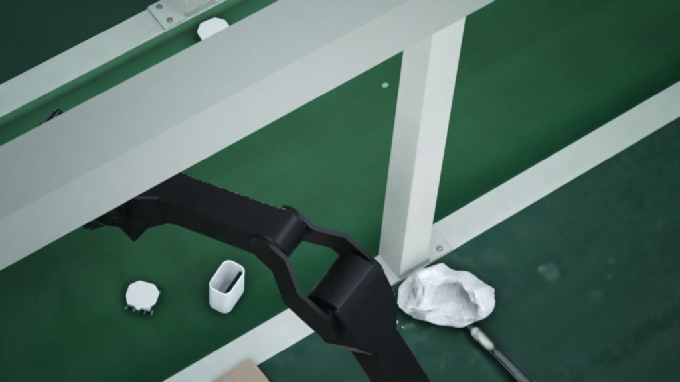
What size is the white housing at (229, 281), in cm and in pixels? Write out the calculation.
Real span ≈ 5.9 cm
Opposite edges: (212, 308), (240, 265)
Apparent span = sqrt((240 - 212)^2 + (308 - 265)^2) = 51 px
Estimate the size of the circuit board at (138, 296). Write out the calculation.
Real span ≈ 3.6 cm
Opposite edges: (126, 293), (157, 302)
Apparent span = sqrt((157 - 126)^2 + (302 - 293)^2) = 32 px
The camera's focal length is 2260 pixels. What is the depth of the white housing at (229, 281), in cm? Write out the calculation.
Distance from the camera = focal length * real span / apparent span = 2260 * 5.9 / 51 = 261.5 cm
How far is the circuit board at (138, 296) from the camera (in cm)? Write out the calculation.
Distance from the camera = focal length * real span / apparent span = 2260 * 3.6 / 32 = 254.2 cm
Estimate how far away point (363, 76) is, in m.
2.688
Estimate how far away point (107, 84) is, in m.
2.663
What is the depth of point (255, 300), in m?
2.515
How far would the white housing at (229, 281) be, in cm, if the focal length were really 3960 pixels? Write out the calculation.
Distance from the camera = focal length * real span / apparent span = 3960 * 5.9 / 51 = 458.1 cm
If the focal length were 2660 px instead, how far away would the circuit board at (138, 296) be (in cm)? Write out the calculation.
Distance from the camera = focal length * real span / apparent span = 2660 * 3.6 / 32 = 299.2 cm
